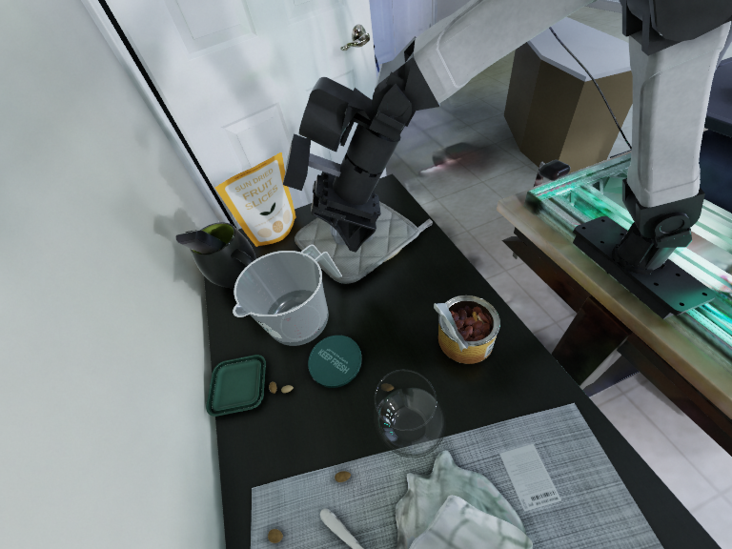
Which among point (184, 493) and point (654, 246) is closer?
point (184, 493)

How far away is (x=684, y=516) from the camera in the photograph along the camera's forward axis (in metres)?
0.358

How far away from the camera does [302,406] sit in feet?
1.623

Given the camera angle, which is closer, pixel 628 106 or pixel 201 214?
pixel 201 214

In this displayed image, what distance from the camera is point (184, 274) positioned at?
25.22 inches

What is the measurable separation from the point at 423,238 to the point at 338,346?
11.47 inches

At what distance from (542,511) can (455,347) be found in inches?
8.12

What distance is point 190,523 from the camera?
1.213 feet

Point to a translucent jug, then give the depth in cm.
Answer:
(301, 309), 47.3 cm

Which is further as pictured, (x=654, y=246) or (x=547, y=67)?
(x=547, y=67)

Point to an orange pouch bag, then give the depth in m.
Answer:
(267, 223), 0.700 m

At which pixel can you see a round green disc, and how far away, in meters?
(333,352), 0.537 meters

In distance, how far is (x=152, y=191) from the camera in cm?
64.6

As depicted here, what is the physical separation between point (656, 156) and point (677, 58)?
11.1 centimetres

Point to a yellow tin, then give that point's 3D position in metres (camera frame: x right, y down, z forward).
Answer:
[482,348], at (0.165, 0.104, 0.464)

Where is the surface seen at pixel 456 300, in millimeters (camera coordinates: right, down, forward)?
(138, 40, 506)

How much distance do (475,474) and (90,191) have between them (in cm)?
61.3

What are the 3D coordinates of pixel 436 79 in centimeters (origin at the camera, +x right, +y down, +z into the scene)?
(7.1, -19.9, 33.5)

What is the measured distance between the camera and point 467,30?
1.009ft

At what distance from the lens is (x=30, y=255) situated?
300 millimetres

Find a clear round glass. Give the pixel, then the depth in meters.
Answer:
[402, 399], 0.465 meters

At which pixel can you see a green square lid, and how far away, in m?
(240, 396), 0.515 m

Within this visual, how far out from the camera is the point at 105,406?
31.7 centimetres
